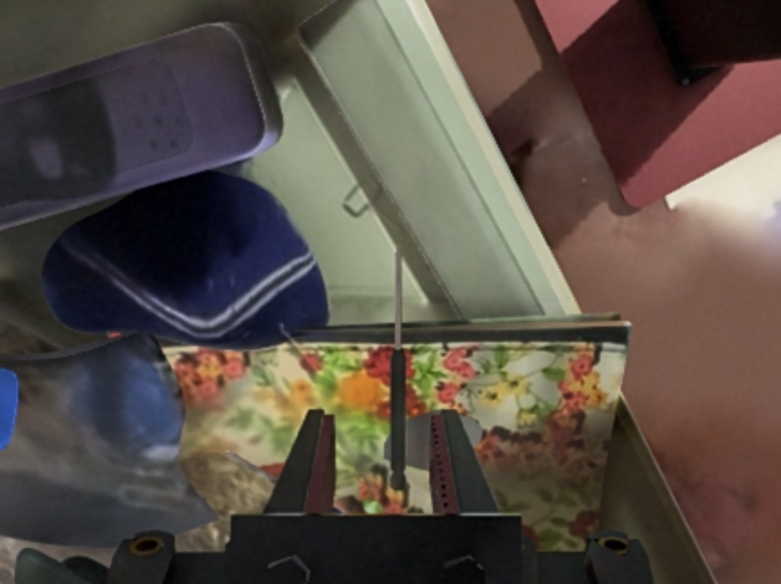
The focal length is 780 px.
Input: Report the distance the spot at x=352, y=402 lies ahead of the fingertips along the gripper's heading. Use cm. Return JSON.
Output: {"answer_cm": 3.7}
